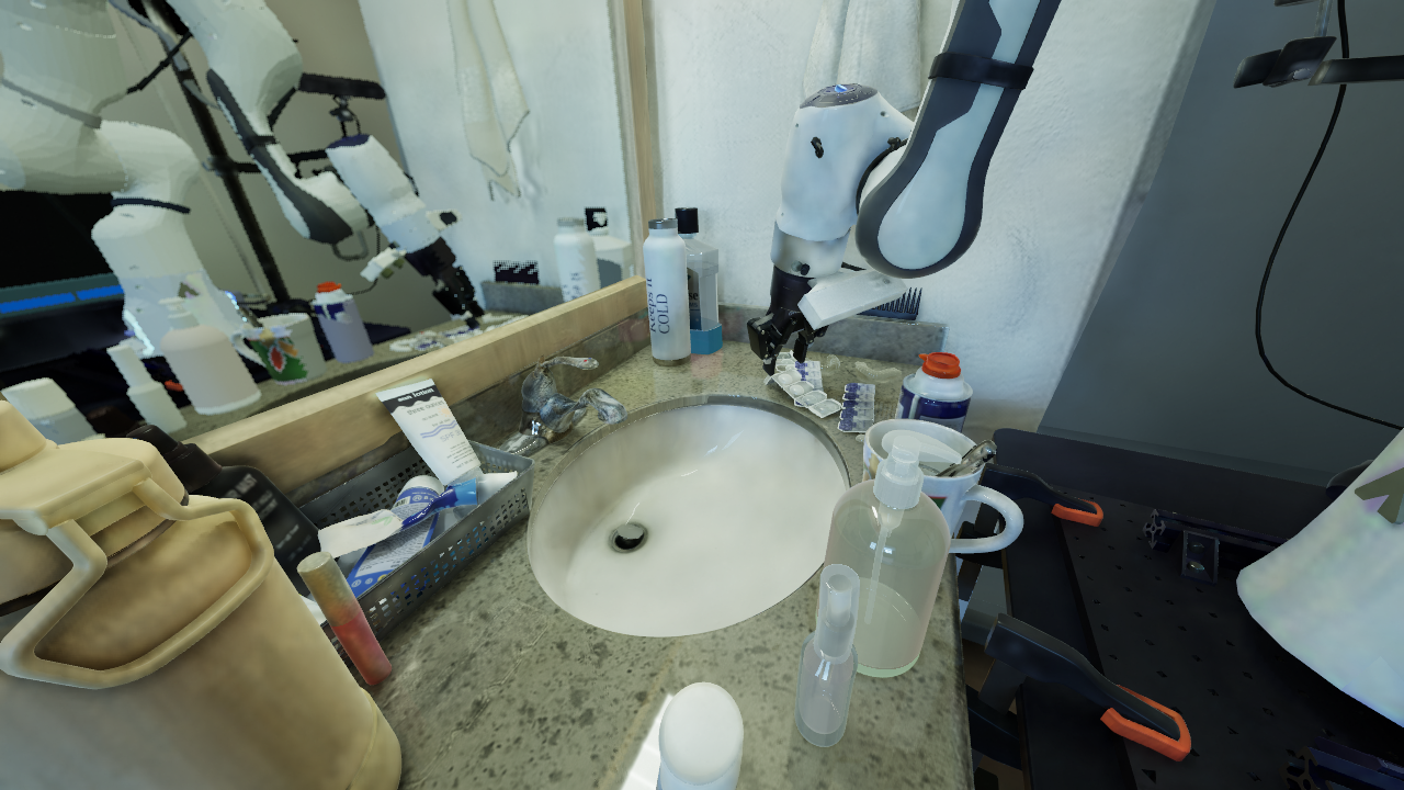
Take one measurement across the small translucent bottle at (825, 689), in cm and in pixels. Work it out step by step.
True size ≈ 3.1 cm
Endpoints: (796, 684), (850, 695)
Apparent size = sqrt((850 - 796)^2 + (695 - 684)^2) = 55 px
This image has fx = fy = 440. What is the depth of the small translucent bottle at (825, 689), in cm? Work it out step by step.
Depth = focal length * true size / apparent size = 440 * 3.1 / 55 = 24.8 cm
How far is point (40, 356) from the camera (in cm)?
27.2
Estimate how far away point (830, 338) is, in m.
0.83
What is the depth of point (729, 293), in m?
0.90
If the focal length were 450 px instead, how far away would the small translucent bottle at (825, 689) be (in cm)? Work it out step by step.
Depth = focal length * true size / apparent size = 450 * 3.1 / 55 = 25.4 cm
